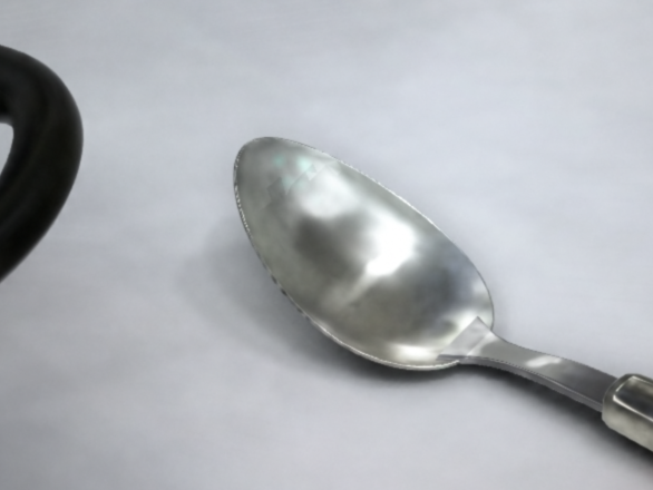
Is the surface at (329, 356) less than 300 millimeters from the camera?
no
What distance separates the spoon located at (343, 275) from the camera? Give it in millimetres.
approximately 516 millimeters
What distance is the surface at (66, 356) from the camera at? Give it in millimetres.
approximately 507 millimeters
What's the depth of the surface at (292, 315) in this frame? Give it in millimetres.
approximately 517 millimeters
please estimate depth for the surface at (145, 105)
Give it in millimetres.
approximately 575 millimeters
Looking at this photo, what's the depth of the surface at (551, 270)? Give it in millimetres.
approximately 528 millimeters
How far apart, point to point, are the surface at (478, 96) and the spoon located at (343, 275)? Give it in millimetres.
approximately 81 millimeters
